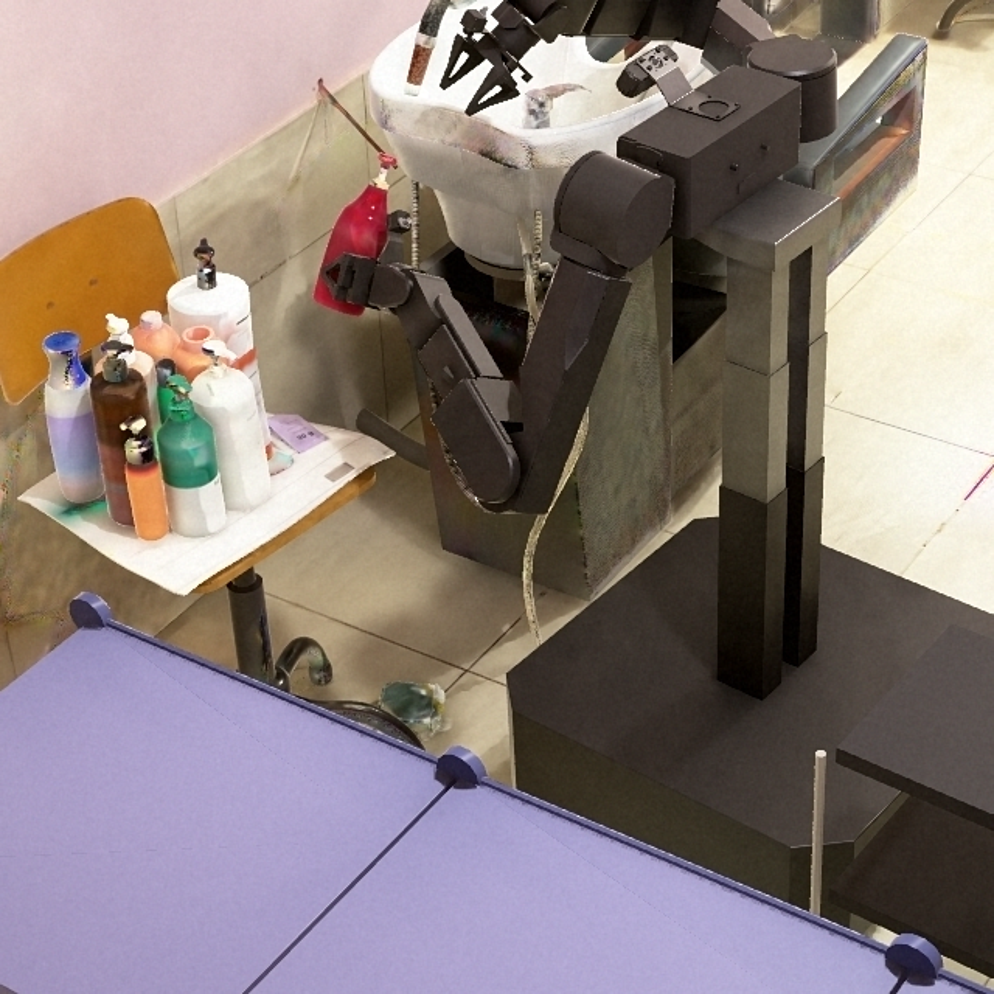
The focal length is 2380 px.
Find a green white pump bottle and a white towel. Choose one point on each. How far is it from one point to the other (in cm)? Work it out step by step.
Green white pump bottle: at (187, 508), depth ~ 326.6 cm
White towel: at (295, 472), depth ~ 341.7 cm
Gap across the image ~ 14.6 cm
Depth gap = 341.7 - 326.6 = 15.1 cm
Straight-line distance = sqrt(gap across the image**2 + depth gap**2) = sqrt(14.6**2 + 15.1**2) = 21.0 cm
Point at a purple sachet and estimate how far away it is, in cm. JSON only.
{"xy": [294, 427], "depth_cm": 350.5}
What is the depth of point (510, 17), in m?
3.276
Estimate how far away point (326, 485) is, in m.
3.394
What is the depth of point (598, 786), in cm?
341.6
